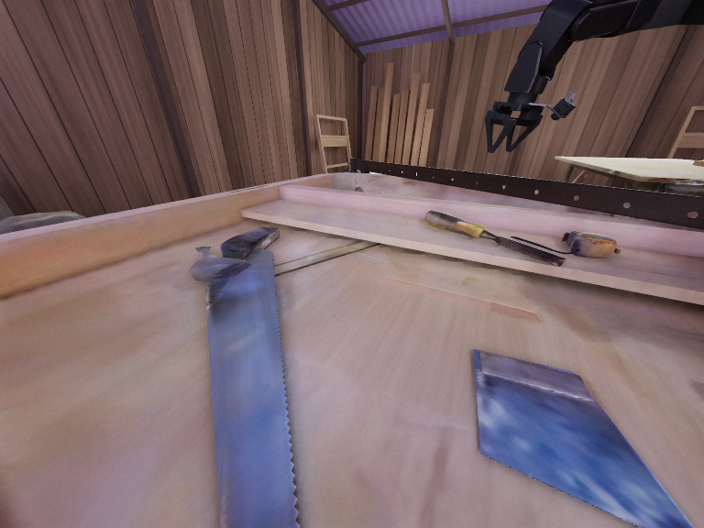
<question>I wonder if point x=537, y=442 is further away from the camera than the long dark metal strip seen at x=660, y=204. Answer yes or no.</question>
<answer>no</answer>
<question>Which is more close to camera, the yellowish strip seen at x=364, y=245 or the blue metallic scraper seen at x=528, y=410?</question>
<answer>The blue metallic scraper is closer.</answer>
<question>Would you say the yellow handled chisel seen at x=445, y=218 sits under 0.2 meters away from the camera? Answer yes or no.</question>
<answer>no</answer>
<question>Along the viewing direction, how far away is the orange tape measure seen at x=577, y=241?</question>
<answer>About 0.389 meters from the camera.</answer>
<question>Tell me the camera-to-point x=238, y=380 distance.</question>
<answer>The camera is 0.220 meters from point x=238, y=380.</answer>
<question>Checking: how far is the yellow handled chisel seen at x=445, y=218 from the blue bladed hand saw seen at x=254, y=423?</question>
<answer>Best guess: 0.462 meters.</answer>
